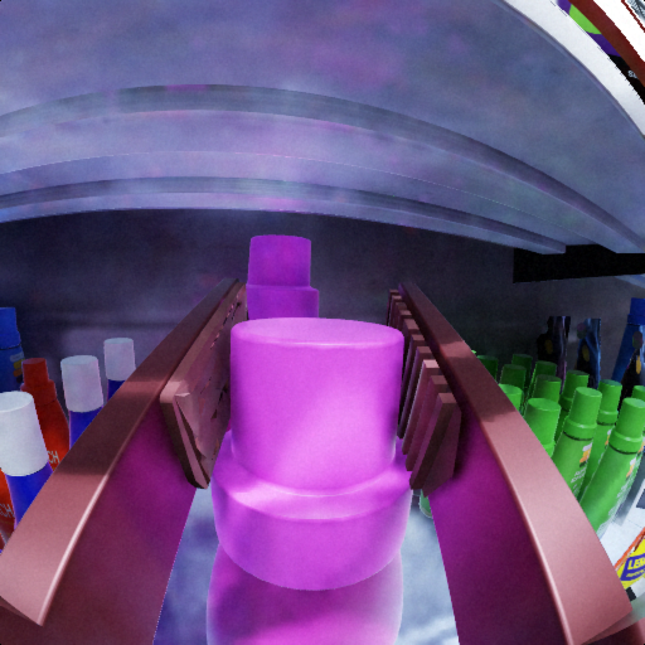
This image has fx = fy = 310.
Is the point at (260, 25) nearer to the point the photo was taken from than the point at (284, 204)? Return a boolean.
True

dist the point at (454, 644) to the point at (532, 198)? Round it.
Roughly 32 cm in a straight line.

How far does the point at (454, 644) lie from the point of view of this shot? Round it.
Somewhere near 13 cm.

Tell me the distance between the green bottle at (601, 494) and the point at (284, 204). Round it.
The distance is about 38 cm.

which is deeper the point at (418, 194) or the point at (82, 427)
That's the point at (418, 194).

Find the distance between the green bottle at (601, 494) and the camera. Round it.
About 17 cm.

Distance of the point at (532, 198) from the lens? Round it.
16 cm or so.

